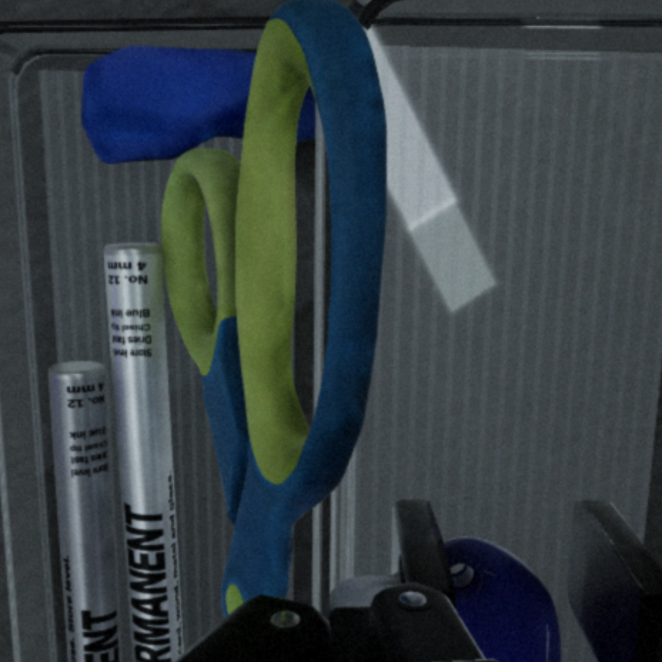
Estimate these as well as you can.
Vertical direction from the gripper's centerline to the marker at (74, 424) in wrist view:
Up
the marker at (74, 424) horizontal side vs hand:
Left
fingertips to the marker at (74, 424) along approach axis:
2.6 centimetres
